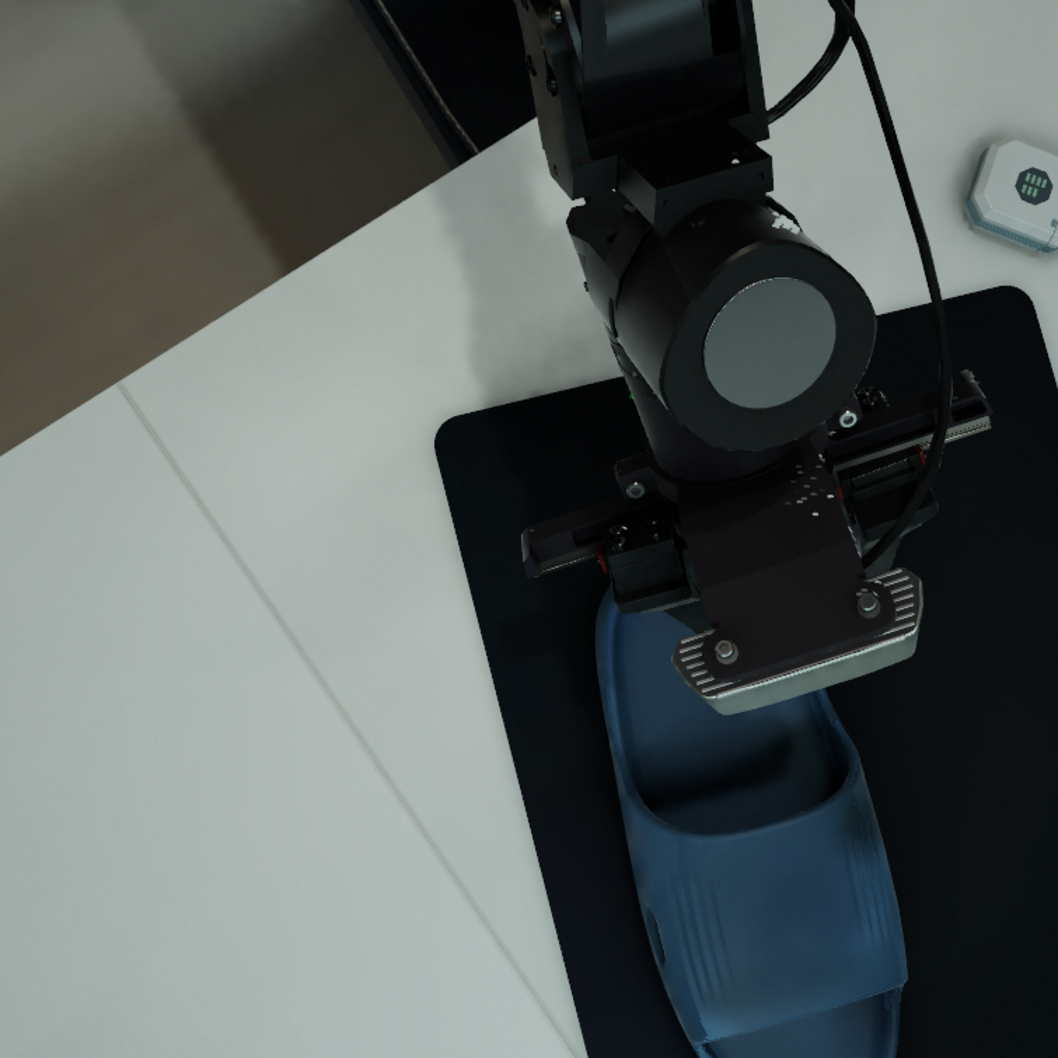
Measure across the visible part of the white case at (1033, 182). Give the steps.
Actual span ≈ 4.6 cm
Endpoints: (1011, 240), (1047, 148)
Span in the image = √((1047 - 1011)² + (240 - 148)²) = 99 px
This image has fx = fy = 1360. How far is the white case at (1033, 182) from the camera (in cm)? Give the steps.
Distance = focal length · actual span / span in the image = 1360 · 4.6 / 99 = 63.2 cm
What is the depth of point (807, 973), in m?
0.563
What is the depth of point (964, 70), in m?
0.675
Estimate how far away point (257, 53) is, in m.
1.408
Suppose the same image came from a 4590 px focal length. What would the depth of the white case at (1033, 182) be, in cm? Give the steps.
Distance = focal length · actual span / span in the image = 4590 · 4.6 / 99 = 213.3 cm
